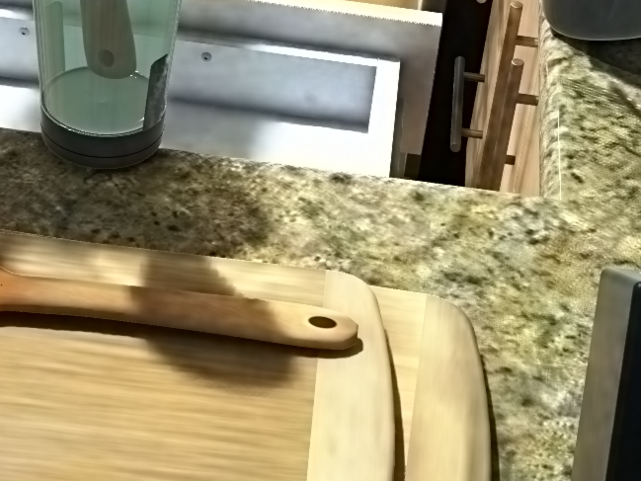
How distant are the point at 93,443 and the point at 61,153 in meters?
0.279

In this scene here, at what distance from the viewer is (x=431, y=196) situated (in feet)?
3.979

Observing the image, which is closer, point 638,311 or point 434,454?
point 638,311

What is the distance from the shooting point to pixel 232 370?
3.346 ft

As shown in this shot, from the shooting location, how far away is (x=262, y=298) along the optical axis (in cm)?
106.7

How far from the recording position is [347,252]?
116.1 cm

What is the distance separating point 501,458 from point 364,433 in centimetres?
8.7

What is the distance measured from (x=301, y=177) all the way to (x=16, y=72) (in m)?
0.356

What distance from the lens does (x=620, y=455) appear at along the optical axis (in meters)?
0.820

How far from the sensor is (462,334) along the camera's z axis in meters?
1.089

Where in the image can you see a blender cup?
(130, 24)

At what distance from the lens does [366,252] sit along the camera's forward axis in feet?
3.816

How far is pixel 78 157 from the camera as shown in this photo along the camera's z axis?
119.4 centimetres

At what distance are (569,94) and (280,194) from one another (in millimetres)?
235

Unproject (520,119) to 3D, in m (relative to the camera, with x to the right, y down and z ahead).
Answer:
(0.185, -0.112, 1.831)

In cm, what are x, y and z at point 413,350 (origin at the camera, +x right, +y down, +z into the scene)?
(5.0, 6.0, 107.4)
